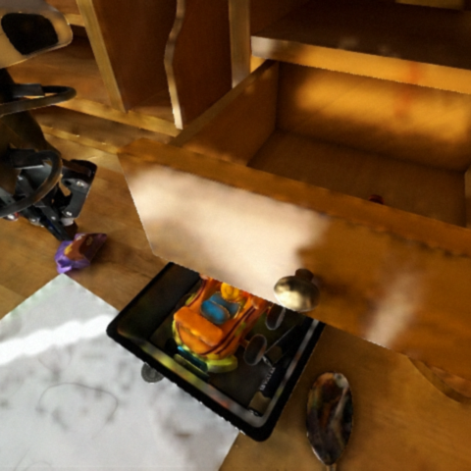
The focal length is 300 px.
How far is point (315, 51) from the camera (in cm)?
21.5
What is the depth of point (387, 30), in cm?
24.2
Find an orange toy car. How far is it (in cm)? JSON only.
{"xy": [226, 309], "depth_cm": 28.2}
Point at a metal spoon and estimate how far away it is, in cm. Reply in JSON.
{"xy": [335, 400], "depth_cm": 28.5}
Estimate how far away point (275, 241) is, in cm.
14.0
